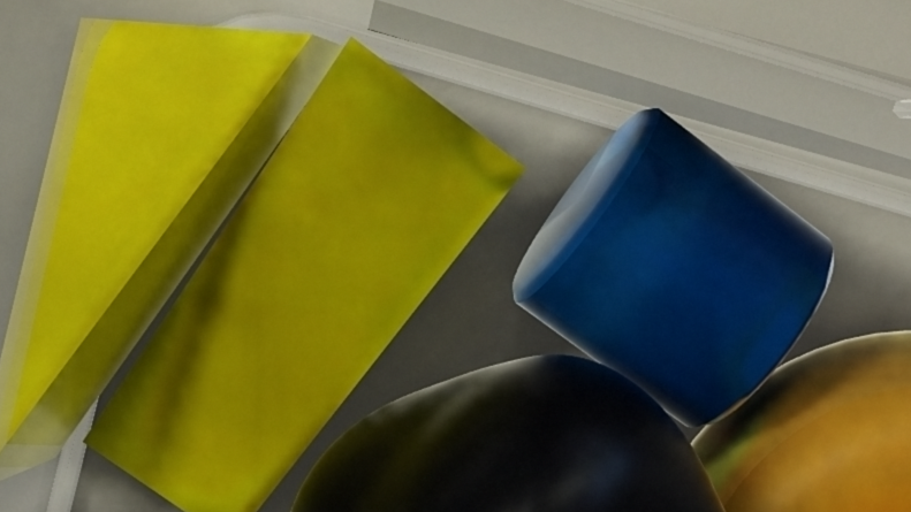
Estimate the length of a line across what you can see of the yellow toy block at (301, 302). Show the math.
Actual span ≈ 2.4 cm
Endpoints: (216, 238), (376, 358)
Span in the image = √((376 − 216)² + (358 − 238)²) = 200 px
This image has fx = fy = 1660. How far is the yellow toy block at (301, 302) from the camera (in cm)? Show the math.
Depth = focal length × actual span ÷ span in the image = 1660 × 2.4 ÷ 200 = 19.9 cm
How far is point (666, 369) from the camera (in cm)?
20.1
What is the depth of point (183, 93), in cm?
18.7
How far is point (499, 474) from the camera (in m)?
0.17
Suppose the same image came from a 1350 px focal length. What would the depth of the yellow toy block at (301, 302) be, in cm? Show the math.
Depth = focal length × actual span ÷ span in the image = 1350 × 2.4 ÷ 200 = 16.2 cm
